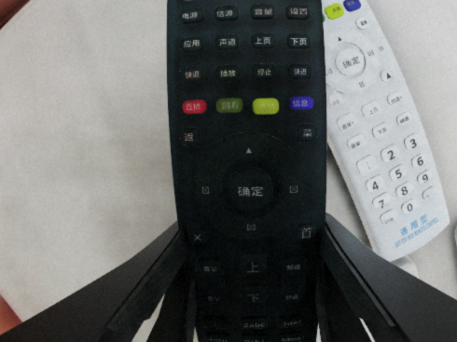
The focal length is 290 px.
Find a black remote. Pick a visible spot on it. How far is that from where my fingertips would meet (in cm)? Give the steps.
Where the fingertips would meet: pixel (252, 231), depth ≈ 9.9 cm
Black remote: pixel (270, 139), depth ≈ 7.9 cm
Forward = object depth - fingertip depth = 7.9 - 9.9 = -2.0 cm
Right of the fingertips ≈ 0.5 cm
Down from the fingertips ≈ -3.2 cm
Total distance = √(forward² + right² + down²) = √((-2.0)² + 0.5² + (-3.2)²) = 3.8 cm
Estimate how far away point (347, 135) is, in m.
0.132
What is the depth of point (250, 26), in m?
0.075
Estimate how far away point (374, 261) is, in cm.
6.1
